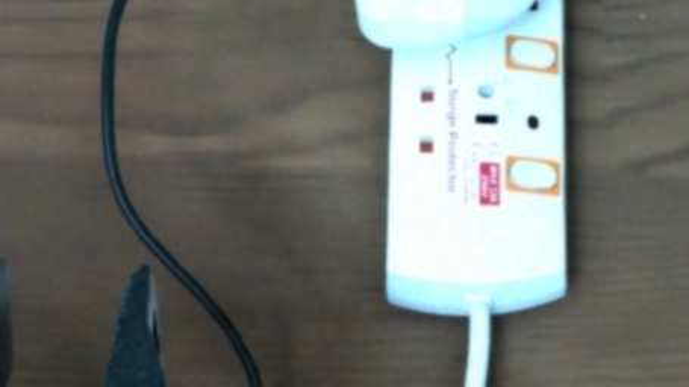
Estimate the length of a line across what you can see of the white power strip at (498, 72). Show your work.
Real span ≈ 6.5 cm
Edge pixels: (392, 72), (564, 72)
Span in the image = 564 - 392 = 172 px
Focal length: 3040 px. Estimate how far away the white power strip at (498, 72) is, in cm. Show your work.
Depth = focal length · real span / span in the image = 3040 · 6.5 / 172 = 114.9 cm
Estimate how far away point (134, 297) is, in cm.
87.8
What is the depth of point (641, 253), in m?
1.130
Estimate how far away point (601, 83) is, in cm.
117.1
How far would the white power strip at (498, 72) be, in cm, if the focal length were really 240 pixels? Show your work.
Depth = focal length · real span / span in the image = 240 · 6.5 / 172 = 9.1 cm
